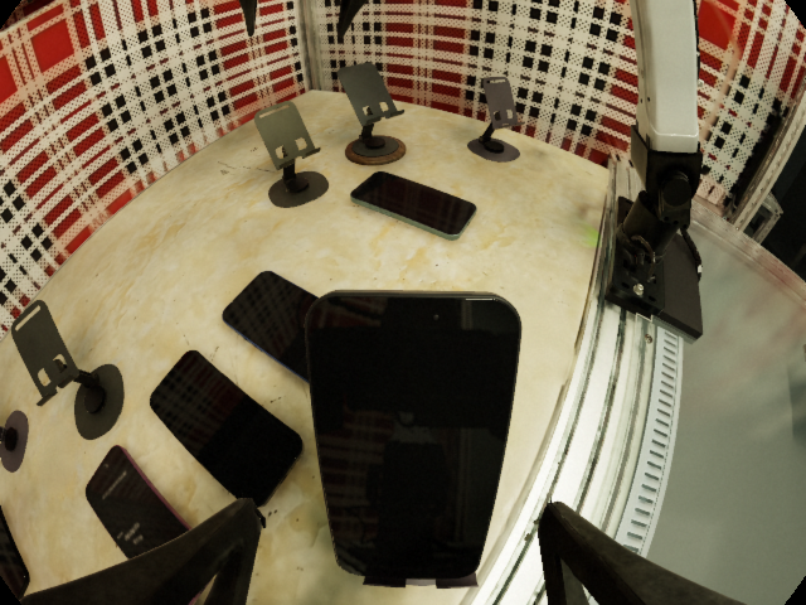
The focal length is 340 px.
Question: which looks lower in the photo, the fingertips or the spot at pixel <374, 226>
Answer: the fingertips

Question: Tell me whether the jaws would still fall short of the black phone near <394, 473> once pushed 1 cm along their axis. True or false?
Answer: true

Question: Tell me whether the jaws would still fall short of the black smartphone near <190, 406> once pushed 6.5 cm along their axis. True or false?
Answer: true

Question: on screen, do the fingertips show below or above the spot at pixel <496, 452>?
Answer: below

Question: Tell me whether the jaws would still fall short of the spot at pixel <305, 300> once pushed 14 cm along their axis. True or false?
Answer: true

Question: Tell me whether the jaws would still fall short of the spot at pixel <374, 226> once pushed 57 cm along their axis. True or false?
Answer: false

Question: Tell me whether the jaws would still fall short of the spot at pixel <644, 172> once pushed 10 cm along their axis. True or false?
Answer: true

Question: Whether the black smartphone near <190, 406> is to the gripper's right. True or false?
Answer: false

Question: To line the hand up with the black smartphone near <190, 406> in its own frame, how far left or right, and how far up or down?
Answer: left by 17.9 cm, down by 5.9 cm

